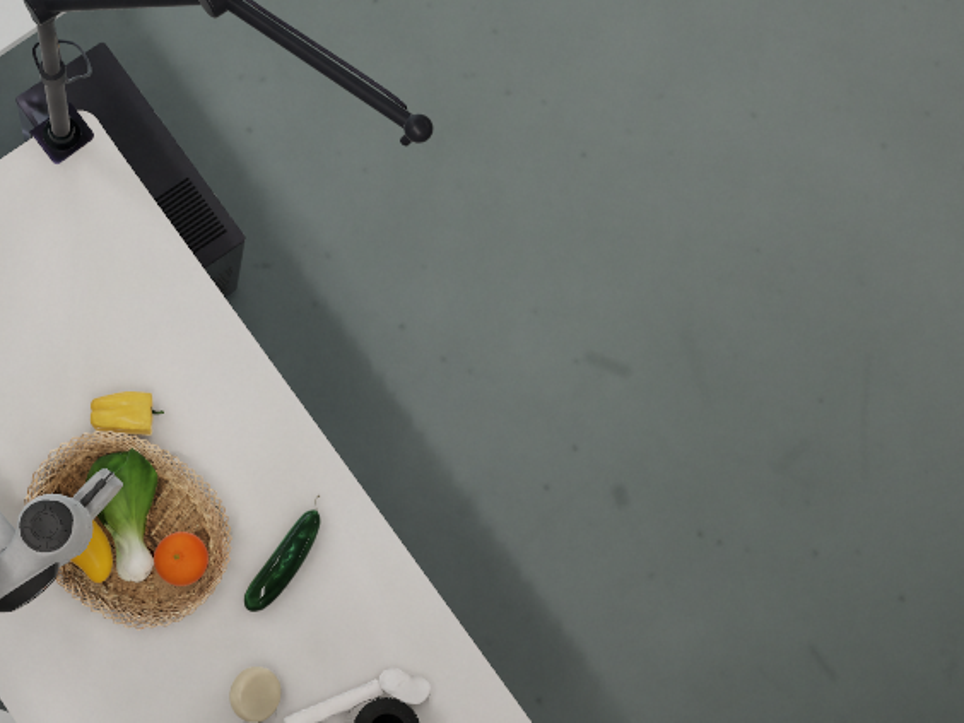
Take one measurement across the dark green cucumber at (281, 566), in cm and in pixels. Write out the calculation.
Actual span ~ 16.9 cm
Edge pixels: (249, 610), (319, 515)
Apparent span = sqrt((319 - 249)**2 + (610 - 515)**2) = 118 px
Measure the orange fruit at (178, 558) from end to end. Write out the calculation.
Actual span ~ 7.7 cm
Edge pixels: (153, 558), (208, 558)
Apparent span = 208 - 153 = 55 px
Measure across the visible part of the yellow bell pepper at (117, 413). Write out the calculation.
Actual span ~ 10.6 cm
Edge pixels: (91, 413), (163, 413)
Apparent span = 163 - 91 = 72 px
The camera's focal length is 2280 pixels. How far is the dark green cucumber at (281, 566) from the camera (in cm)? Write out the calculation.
Distance from the camera = focal length * actual span / apparent span = 2280 * 16.9 / 118 = 326.5 cm
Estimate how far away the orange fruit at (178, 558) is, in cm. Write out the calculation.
Distance from the camera = focal length * actual span / apparent span = 2280 * 7.7 / 55 = 319.2 cm
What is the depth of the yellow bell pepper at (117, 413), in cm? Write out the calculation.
Distance from the camera = focal length * actual span / apparent span = 2280 * 10.6 / 72 = 335.7 cm
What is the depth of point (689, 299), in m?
4.285
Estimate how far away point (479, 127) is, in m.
4.325
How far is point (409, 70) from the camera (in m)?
4.337
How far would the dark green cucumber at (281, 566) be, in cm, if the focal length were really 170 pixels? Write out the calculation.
Distance from the camera = focal length * actual span / apparent span = 170 * 16.9 / 118 = 24.3 cm
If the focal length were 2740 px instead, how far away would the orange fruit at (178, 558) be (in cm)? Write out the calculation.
Distance from the camera = focal length * actual span / apparent span = 2740 * 7.7 / 55 = 383.6 cm
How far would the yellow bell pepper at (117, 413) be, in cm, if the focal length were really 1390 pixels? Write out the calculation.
Distance from the camera = focal length * actual span / apparent span = 1390 * 10.6 / 72 = 204.6 cm
